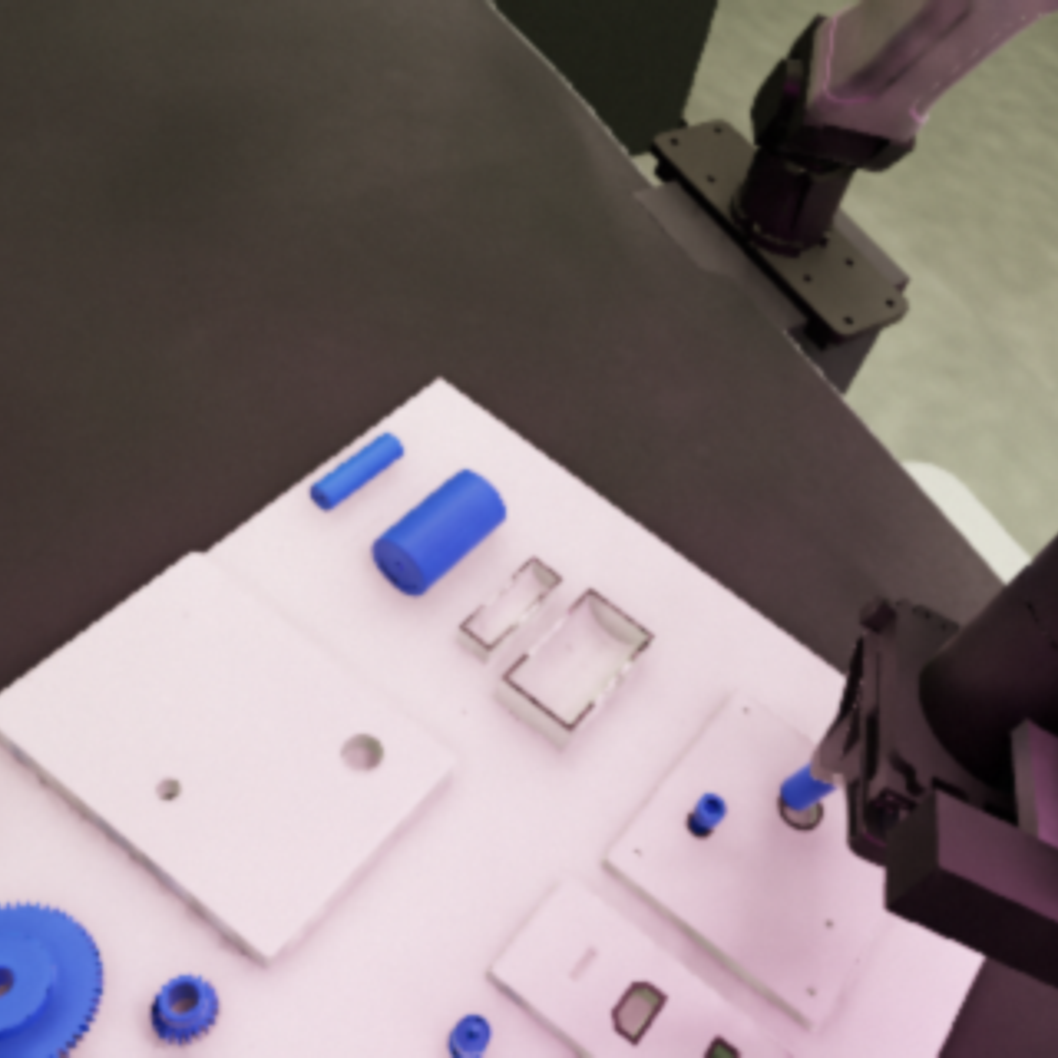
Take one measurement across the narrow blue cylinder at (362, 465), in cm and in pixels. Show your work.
Actual size ≈ 5.1 cm
Opposite edges: (314, 502), (398, 439)
Apparent size = √((398 - 314)² + (502 - 439)²) = 105 px
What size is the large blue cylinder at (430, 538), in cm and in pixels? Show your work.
Actual size ≈ 6.5 cm
Opposite edges: (387, 578), (492, 483)
Apparent size = √((492 - 387)² + (578 - 483)²) = 142 px
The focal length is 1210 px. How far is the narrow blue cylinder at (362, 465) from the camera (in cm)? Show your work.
Depth = focal length · actual size / apparent size = 1210 · 5.1 / 105 = 58.8 cm
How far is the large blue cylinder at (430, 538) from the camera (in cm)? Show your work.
Depth = focal length · actual size / apparent size = 1210 · 6.5 / 142 = 55.4 cm
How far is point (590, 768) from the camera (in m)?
0.54
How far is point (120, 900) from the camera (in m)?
0.45
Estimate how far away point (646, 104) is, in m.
1.94
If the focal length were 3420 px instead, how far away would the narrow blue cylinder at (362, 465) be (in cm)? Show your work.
Depth = focal length · actual size / apparent size = 3420 · 5.1 / 105 = 166.1 cm
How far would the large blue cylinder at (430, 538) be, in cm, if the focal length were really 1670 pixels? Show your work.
Depth = focal length · actual size / apparent size = 1670 · 6.5 / 142 = 76.4 cm
